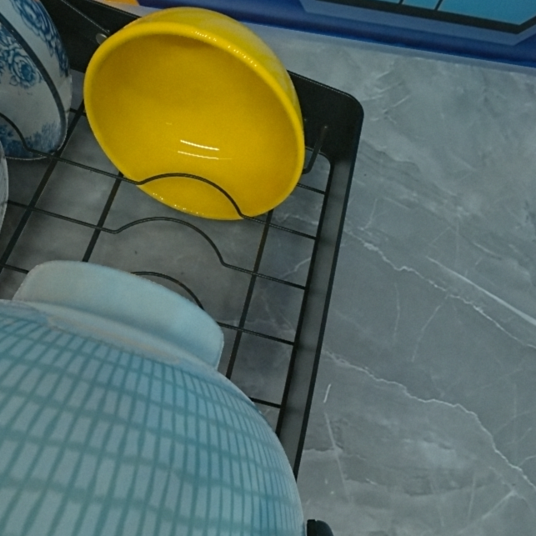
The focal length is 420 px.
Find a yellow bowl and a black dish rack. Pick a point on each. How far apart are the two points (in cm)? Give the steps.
Yellow bowl: at (197, 100), depth ~ 24.7 cm
Black dish rack: at (329, 138), depth ~ 27.2 cm
Difference in the image plane ~ 8.2 cm
Depth difference = 27.2 - 24.7 = 2.5 cm
Straight-line distance = sqrt(difference in the image plane**2 + depth difference**2) = sqrt(8.2**2 + 2.5**2) = 8.6 cm
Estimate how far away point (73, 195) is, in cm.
26.1
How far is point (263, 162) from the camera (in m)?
0.255
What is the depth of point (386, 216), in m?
0.307
